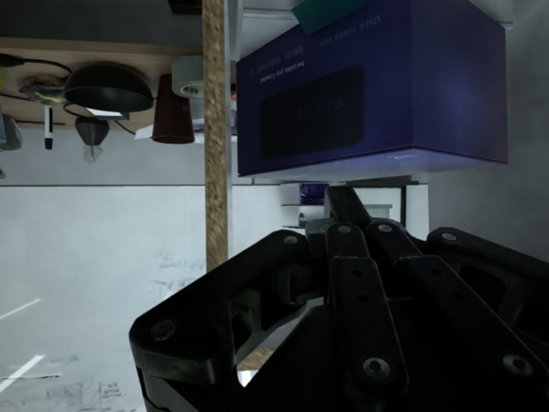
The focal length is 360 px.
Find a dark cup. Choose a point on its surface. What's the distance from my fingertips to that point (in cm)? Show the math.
Where the fingertips would meet: at (336, 205), depth ≈ 16.4 cm
Dark cup: at (176, 118), depth ≈ 74.3 cm
Forward = object depth - fingertip depth = 74.3 - 16.4 = 57.9 cm
Right of the fingertips ≈ -22.9 cm
Down from the fingertips ≈ -18.0 cm
Total distance = √(forward² + right² + down²) = √(57.9² + (-22.9)² + (-18.0)²) = 64.8 cm
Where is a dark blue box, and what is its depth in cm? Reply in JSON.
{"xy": [357, 106], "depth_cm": 22.4}
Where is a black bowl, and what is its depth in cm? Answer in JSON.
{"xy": [121, 91], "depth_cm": 80.9}
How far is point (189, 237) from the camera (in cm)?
129.7
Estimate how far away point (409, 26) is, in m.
0.20
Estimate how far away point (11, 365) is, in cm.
120.2
